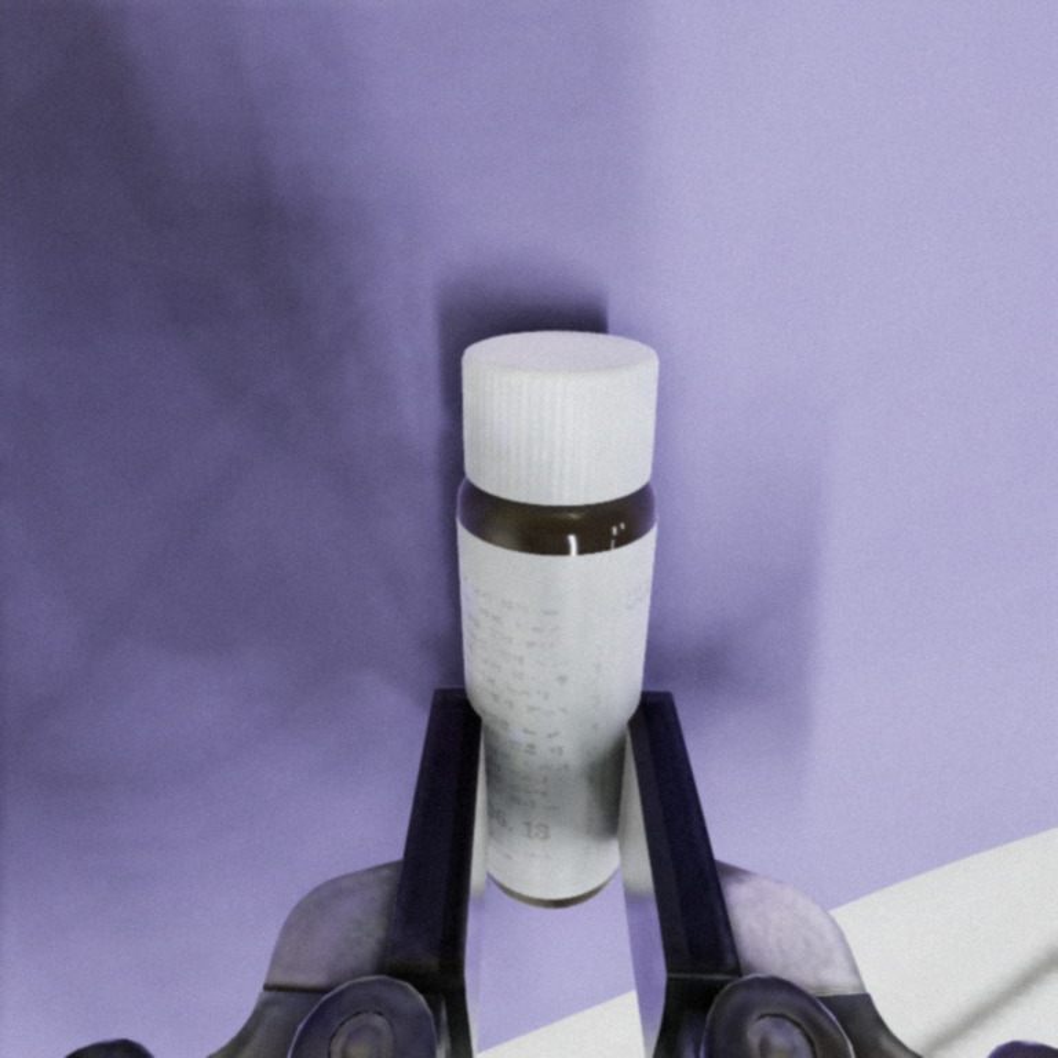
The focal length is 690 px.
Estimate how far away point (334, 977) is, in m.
0.06
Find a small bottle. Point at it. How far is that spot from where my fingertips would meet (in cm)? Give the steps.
Where the fingertips would meet: pixel (551, 735), depth ≈ 9.9 cm
Small bottle: pixel (576, 408), depth ≈ 6.6 cm
Forward = object depth − fingertip depth = 6.6 − 9.9 = -3.3 cm
Right of the fingertips ≈ 0.1 cm
Down from the fingertips ≈ -4.1 cm
Total distance = √(forward² + right² + down²) = √((-3.3)² + 0.1² + (-4.1)²) = 5.3 cm
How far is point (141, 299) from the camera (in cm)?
8.8
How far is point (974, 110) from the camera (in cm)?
7.8
